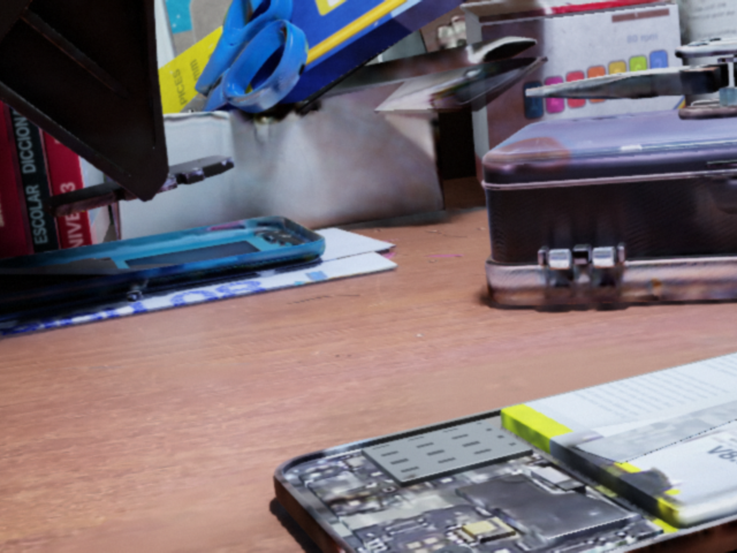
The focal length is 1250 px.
Please verify whether the lens is less than 40 centimetres from the blue scissors located at (261, 33). No.
Who's closer to the camera, the teal phone back cover located at (211, 256) or the spot at pixel (67, 324)? The spot at pixel (67, 324).
In this picture, how far from the camera is the tool box located at (616, 174)? Approximately 34.9 centimetres.
how far between the teal phone back cover located at (211, 256) and the tool box located at (616, 174) Approximately 18.6 centimetres.
Between the blue scissors located at (261, 33) and the spot at pixel (643, 12), how far is it? Approximately 16.9 centimetres.
what is distance of the spot at pixel (556, 531) to the camera Approximately 19.8 centimetres.
Estimate the distance from the camera to the spot at pixel (643, 12). Approximately 54.0 centimetres.
